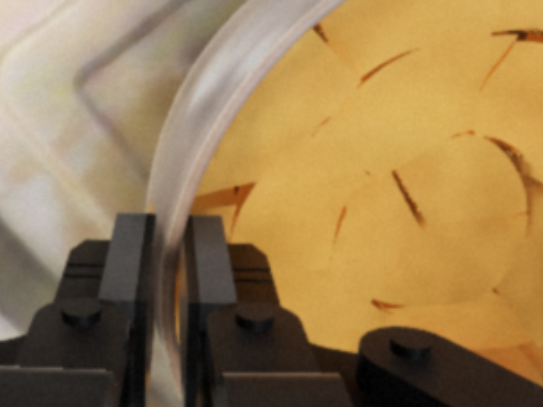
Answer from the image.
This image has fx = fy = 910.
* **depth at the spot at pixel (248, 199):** 16.2 centimeters
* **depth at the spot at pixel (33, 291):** 21.2 centimeters
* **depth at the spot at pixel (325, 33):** 14.2 centimeters
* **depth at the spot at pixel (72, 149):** 20.6 centimeters
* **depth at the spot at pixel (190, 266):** 13.3 centimeters
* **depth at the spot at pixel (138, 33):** 20.0 centimeters
